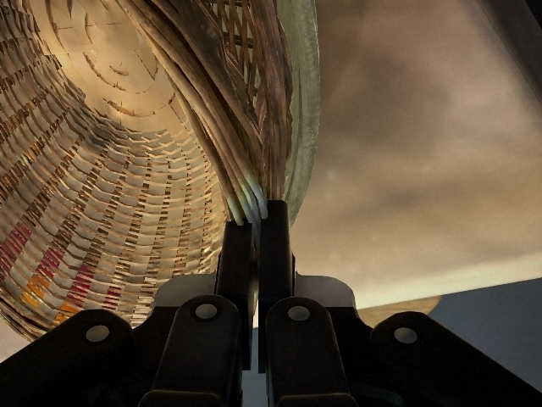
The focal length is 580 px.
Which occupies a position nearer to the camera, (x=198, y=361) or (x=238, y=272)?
(x=198, y=361)

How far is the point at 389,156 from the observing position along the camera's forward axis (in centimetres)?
25.6

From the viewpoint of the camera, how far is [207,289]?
11.8cm

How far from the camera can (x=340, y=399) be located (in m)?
0.084

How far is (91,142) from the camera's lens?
0.794 ft

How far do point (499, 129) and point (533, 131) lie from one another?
0.040 feet

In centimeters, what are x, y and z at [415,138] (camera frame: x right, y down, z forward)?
(6.0, -2.7, 24.4)

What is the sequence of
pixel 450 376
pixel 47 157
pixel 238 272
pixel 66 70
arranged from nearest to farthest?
pixel 450 376, pixel 238 272, pixel 66 70, pixel 47 157

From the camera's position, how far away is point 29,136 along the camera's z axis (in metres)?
0.240

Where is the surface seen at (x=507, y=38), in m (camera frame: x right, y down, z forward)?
(0.082, -0.057, 0.202)

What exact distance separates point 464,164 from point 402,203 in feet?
0.125

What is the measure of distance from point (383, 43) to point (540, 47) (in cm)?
6.0

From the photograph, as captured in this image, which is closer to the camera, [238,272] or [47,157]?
[238,272]

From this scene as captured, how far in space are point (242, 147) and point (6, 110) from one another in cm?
15.4

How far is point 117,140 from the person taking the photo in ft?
0.783

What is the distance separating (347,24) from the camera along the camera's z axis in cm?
22.1

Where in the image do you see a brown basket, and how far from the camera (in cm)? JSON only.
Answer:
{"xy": [201, 66], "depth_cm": 10.7}

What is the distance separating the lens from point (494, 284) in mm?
283
